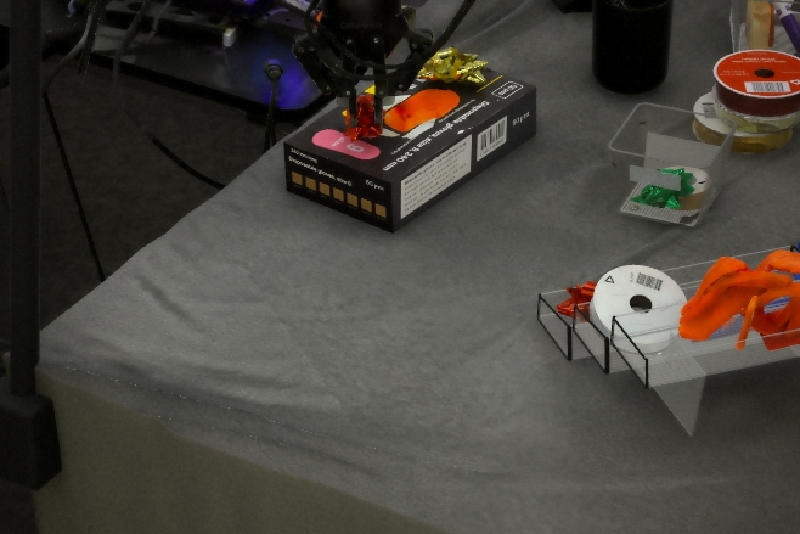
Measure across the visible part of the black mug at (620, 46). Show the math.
Real size ≈ 7.9 cm
Edge pixels: (592, 46), (669, 47)
Size in pixels = √((669 - 592)² + (47 - 46)²) = 77 px
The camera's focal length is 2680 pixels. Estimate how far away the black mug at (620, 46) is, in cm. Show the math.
Distance = focal length × real size / size in pixels = 2680 × 7.9 / 77 = 275.0 cm
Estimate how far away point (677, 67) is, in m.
2.81
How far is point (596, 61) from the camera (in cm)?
275.3
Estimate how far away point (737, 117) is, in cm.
265.1
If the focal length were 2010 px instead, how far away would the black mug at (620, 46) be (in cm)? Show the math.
Distance = focal length × real size / size in pixels = 2010 × 7.9 / 77 = 206.2 cm
